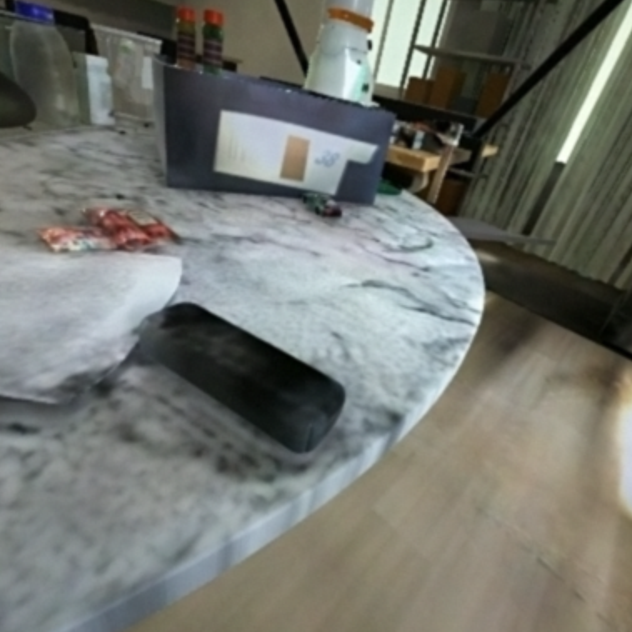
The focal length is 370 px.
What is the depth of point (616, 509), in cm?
109.4
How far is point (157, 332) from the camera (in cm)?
17.4
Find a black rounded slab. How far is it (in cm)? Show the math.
Pixel: (184, 339)
Endpoints: (219, 401), (261, 338)
Apparent span = √((261 - 219)² + (401 - 338)²) = 76 px
Real span ≈ 3.6 cm
Depth = focal length × real span / apparent span = 370 × 3.6 / 76 = 17.5 cm
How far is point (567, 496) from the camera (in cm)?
110.0
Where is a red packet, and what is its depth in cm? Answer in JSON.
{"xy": [104, 219], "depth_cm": 28.8}
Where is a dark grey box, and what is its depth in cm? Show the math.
Pixel: (319, 154)
Endpoints: (155, 118), (381, 173)
Apparent span = √((381 - 155)² + (173 - 118)²) = 233 px
Real span ≈ 27.5 cm
Depth = focal length × real span / apparent span = 370 × 27.5 / 233 = 43.7 cm
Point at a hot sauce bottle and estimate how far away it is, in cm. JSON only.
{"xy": [184, 62], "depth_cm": 53.5}
